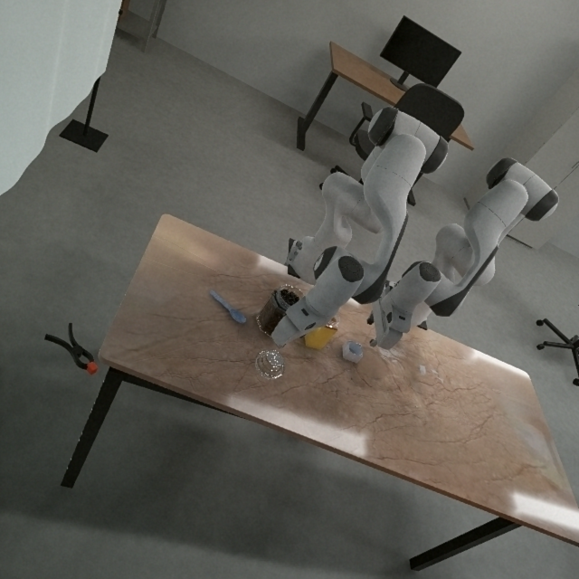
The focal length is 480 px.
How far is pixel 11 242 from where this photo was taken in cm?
213.9

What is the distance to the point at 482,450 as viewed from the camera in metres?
1.562

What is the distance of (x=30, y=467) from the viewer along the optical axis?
1589mm

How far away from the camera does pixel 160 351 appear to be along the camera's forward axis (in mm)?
1227

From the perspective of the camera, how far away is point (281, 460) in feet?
6.743

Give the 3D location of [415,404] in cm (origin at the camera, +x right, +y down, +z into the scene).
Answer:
(41.2, 37.7, 155.6)

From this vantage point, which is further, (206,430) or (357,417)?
(206,430)

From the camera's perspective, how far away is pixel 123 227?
99.65 inches

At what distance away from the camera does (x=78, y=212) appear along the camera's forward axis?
8.039ft

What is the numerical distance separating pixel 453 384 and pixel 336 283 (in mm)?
889

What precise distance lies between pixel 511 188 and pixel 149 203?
2.045 m

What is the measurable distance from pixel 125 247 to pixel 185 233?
39.47 inches

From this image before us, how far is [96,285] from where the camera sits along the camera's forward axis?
2.202m

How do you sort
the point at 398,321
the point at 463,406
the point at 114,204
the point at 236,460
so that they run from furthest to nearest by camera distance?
the point at 114,204, the point at 236,460, the point at 463,406, the point at 398,321

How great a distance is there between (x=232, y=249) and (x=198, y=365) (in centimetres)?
51.5

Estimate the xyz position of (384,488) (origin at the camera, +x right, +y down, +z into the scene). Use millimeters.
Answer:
(444, 928, 2215)

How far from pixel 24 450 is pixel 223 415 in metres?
0.758

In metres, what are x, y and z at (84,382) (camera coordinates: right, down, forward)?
(-0.805, 0.364, 1.871)

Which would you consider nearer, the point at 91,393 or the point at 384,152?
the point at 384,152

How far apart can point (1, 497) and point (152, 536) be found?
1.624 ft

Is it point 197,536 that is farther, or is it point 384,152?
point 197,536

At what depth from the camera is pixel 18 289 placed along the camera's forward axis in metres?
2.002

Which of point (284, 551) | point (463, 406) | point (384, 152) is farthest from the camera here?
point (284, 551)
